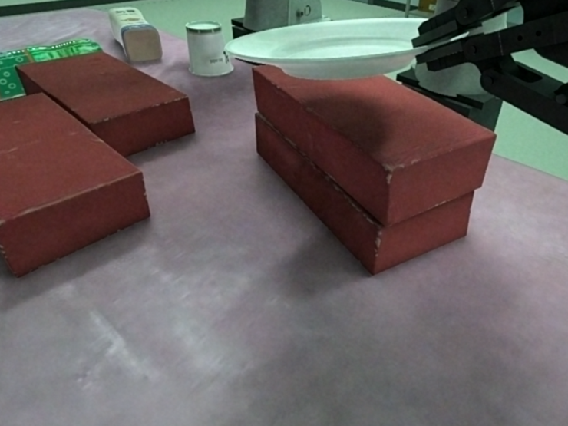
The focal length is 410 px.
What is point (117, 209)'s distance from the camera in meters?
0.389

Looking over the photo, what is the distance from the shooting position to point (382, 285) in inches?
13.11

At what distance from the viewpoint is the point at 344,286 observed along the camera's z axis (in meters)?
0.335

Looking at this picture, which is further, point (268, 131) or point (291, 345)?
point (268, 131)

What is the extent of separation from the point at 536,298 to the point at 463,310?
0.066 meters

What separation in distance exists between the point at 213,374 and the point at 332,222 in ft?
0.530

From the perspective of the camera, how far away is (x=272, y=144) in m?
0.453

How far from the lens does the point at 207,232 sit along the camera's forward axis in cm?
39.6

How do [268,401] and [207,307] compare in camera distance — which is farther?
[207,307]

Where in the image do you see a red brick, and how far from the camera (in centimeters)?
(439, 231), 35.0 centimeters

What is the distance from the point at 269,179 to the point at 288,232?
0.305 ft

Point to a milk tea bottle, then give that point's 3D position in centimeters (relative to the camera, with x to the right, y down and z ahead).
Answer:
[125, 30], at (-26.6, -31.5, 73.5)

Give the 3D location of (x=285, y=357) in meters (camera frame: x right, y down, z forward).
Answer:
(0.003, 0.098, 0.289)

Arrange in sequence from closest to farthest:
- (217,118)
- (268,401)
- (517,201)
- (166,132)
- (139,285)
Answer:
(268,401) → (139,285) → (517,201) → (166,132) → (217,118)

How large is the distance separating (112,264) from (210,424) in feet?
0.556

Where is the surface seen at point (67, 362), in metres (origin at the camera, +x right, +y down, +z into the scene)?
(-0.138, 0.097, 0.299)

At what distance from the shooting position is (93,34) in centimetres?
92.3

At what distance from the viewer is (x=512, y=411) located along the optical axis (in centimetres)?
24.7

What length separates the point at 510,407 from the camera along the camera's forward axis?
0.248 m

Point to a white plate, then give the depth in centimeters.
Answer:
(300, 47), 34.4 centimeters
